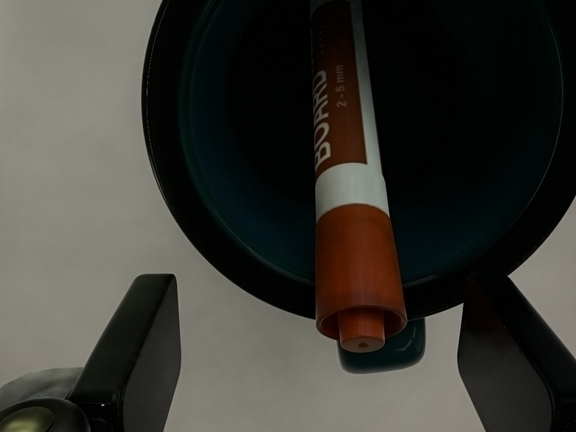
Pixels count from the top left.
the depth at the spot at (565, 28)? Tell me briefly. The depth at the spot at (565, 28) is 11.7 cm.
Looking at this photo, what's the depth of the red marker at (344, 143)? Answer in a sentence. The distance between the lens and the red marker at (344, 143) is 13.7 cm.
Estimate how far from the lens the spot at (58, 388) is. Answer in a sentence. Along the camera's viewing axis, the spot at (58, 388) is 7.4 cm out.
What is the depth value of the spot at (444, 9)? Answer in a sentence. The spot at (444, 9) appears at a camera distance of 17.7 cm.
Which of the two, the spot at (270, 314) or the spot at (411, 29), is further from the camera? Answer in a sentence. Looking at the spot at (270, 314) and the spot at (411, 29), the one further back is the spot at (270, 314).
